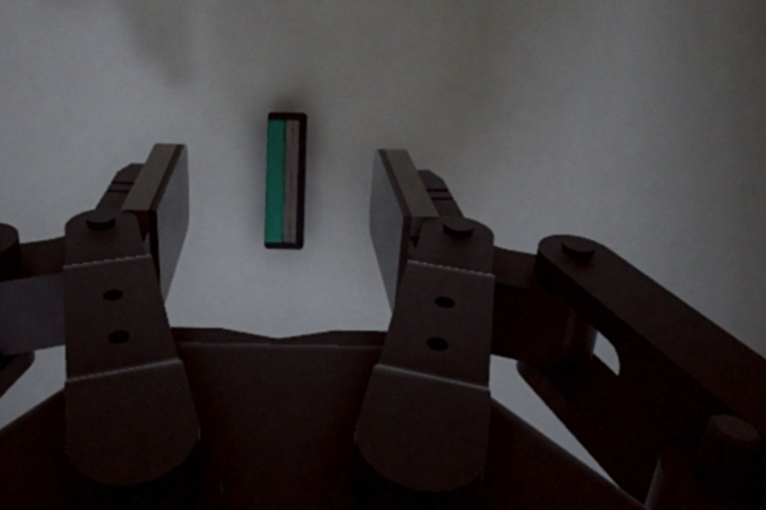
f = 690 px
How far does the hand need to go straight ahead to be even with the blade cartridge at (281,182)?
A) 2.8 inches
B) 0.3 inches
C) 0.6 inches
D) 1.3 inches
D

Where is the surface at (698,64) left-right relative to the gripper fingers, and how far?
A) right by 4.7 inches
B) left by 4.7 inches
A

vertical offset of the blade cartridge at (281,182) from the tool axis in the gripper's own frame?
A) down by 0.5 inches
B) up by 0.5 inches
A

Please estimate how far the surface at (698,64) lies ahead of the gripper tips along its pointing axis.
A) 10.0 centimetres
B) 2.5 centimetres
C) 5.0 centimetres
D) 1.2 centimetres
C

